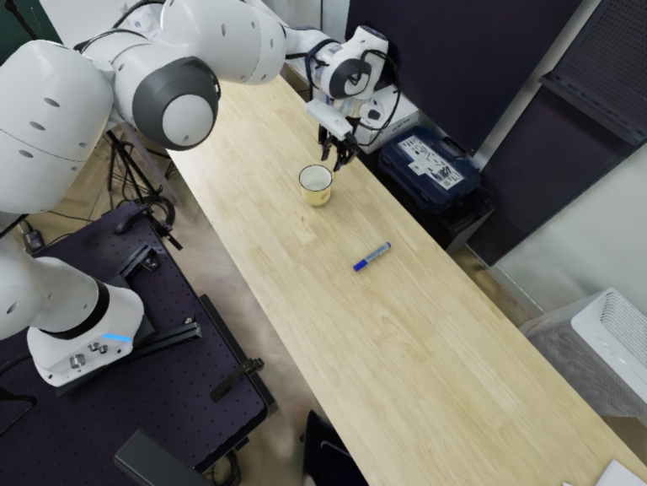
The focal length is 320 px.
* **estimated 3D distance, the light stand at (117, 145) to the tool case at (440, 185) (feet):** 5
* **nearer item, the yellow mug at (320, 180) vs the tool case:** yellow mug
